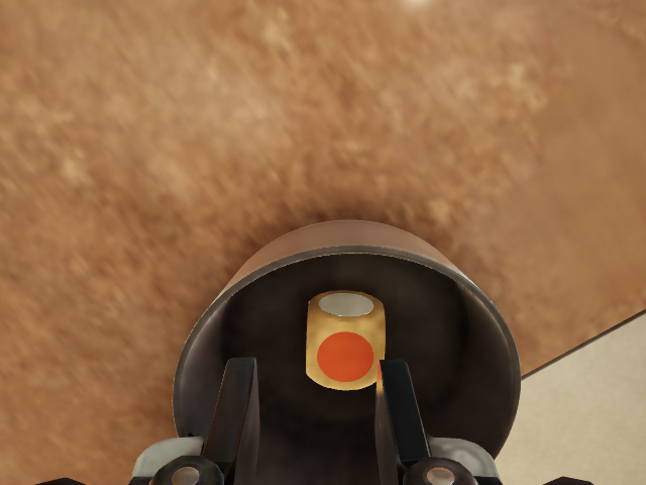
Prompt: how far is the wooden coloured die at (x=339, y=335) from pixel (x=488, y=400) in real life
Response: 4.3 cm.

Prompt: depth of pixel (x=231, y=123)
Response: 17.9 cm.

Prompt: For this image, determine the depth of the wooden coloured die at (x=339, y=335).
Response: 17.2 cm.

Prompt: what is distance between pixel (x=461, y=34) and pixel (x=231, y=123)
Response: 6.5 cm.

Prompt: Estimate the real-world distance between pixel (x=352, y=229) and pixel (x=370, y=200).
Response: 2.1 cm.

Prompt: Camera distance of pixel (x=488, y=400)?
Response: 17.4 cm.

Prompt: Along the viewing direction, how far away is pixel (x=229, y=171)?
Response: 18.3 cm.

